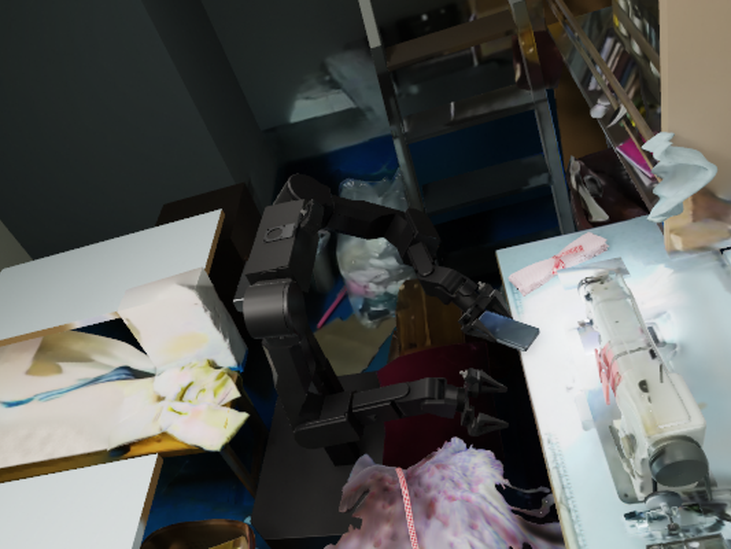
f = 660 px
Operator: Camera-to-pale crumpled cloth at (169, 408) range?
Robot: 7.0 feet.
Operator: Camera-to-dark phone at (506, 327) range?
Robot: 5.5 feet.
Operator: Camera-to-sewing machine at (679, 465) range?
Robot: 3.6 feet.
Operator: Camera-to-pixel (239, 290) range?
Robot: 5.4 feet.
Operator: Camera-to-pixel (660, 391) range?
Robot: 3.9 feet.
